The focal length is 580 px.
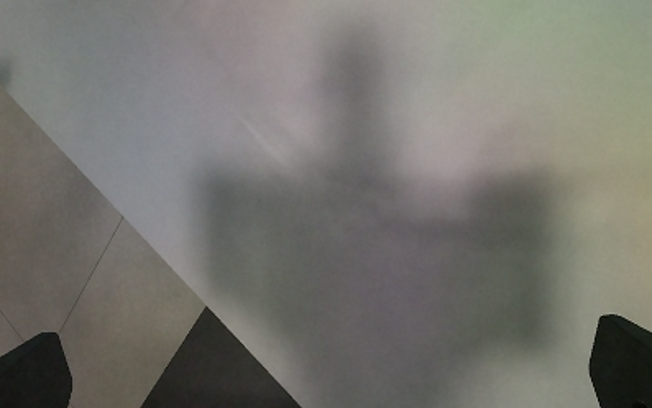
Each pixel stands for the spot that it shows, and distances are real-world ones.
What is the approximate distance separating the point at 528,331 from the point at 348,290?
0.257ft

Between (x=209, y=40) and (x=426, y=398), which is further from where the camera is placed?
(x=209, y=40)

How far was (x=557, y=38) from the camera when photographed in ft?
0.73

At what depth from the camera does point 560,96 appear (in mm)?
224

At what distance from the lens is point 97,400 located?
1430 mm

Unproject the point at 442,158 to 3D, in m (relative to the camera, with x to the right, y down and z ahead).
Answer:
(0.049, -0.019, 0.246)

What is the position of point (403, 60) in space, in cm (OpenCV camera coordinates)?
(3.3, -6.2, 25.0)

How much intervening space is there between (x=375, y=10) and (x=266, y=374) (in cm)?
74.7

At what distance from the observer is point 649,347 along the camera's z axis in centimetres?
9.2

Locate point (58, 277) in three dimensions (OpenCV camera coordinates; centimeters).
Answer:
(-67.8, 18.4, 145.7)

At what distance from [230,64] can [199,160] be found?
0.173 ft

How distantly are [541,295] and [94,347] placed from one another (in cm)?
138.8

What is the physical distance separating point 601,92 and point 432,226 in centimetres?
8.3

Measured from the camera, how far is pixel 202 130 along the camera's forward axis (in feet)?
0.99

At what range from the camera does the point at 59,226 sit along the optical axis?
1.44 meters

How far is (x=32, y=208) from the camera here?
1481 mm

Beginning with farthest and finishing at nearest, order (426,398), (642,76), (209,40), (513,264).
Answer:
(209,40)
(426,398)
(513,264)
(642,76)

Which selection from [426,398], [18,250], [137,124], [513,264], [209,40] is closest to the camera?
[513,264]

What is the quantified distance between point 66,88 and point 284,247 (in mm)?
175

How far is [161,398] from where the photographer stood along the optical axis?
1008 mm

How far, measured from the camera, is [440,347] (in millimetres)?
255

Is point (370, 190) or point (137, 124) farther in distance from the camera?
point (137, 124)

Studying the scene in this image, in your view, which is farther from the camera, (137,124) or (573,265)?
(137,124)
